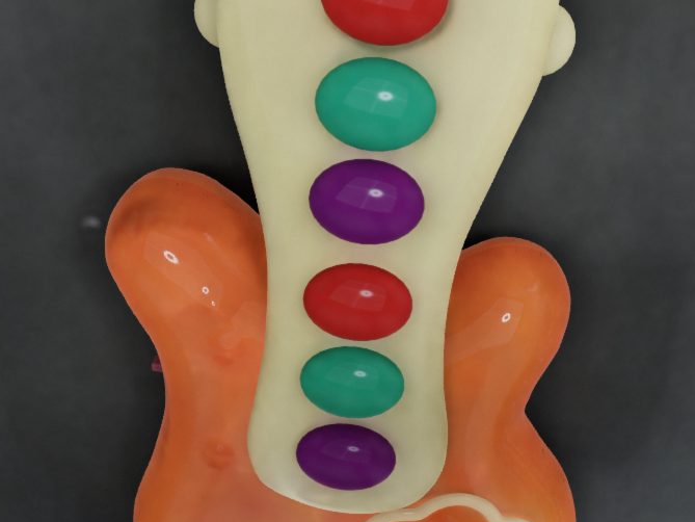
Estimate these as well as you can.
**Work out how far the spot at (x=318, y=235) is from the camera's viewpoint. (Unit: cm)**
13.6 cm

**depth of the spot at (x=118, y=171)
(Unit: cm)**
16.3 cm

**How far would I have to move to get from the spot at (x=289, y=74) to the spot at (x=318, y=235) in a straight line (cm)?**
2.6 cm

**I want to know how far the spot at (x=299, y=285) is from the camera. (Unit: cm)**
14.0 cm

